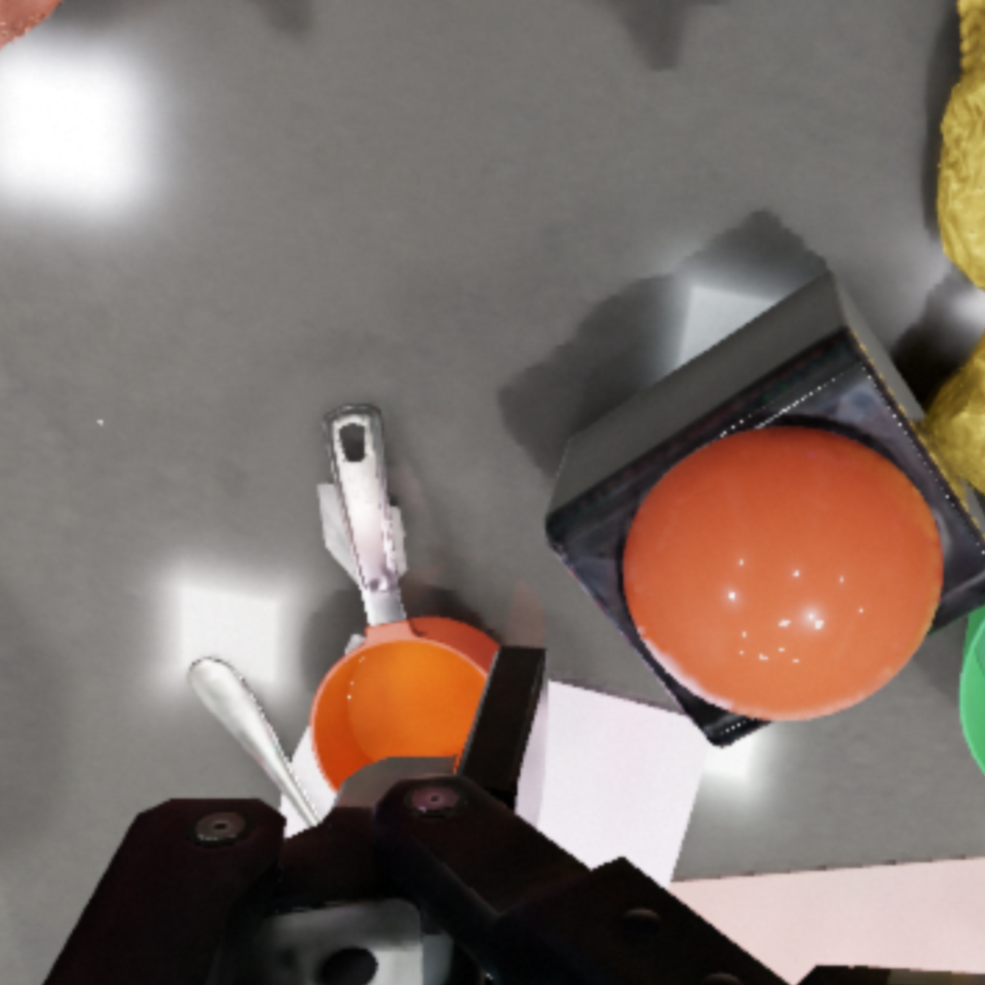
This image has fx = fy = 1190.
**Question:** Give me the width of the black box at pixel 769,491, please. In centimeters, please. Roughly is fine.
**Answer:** I'd estimate 11 cm.

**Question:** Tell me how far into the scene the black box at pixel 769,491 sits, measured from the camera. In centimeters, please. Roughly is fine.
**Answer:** Estimated at 31 cm.

